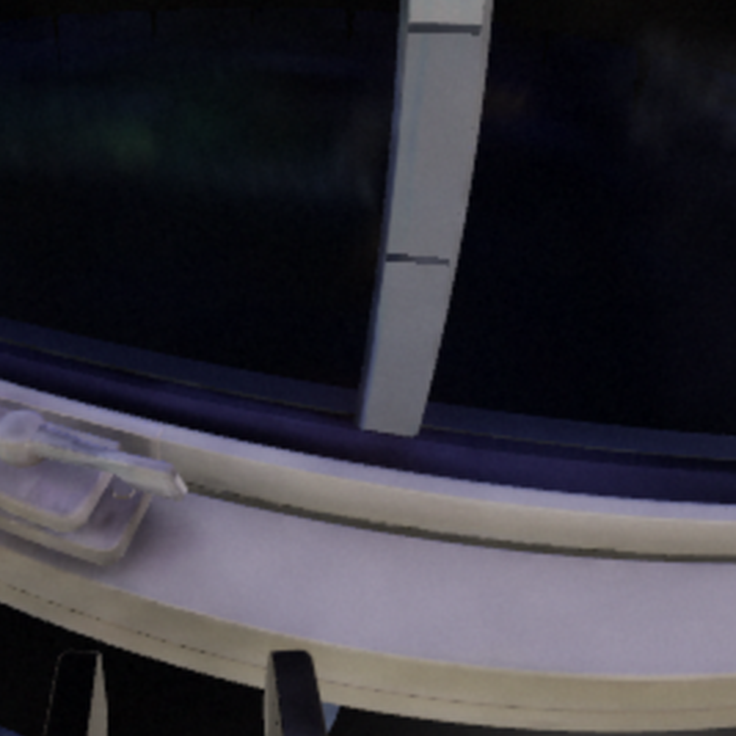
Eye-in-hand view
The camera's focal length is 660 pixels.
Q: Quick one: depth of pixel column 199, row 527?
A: That's 14.7 centimeters.
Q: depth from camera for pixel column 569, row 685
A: Roughly 13.1 centimeters from the viewpoint.
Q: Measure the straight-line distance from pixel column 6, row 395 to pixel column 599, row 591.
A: Close to 15.4 centimeters.
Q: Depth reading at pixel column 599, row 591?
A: 14.5 centimeters or so.
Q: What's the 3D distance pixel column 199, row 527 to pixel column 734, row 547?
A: Around 13.6 centimeters, point to point.
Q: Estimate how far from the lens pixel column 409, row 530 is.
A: Roughly 16.1 centimeters.
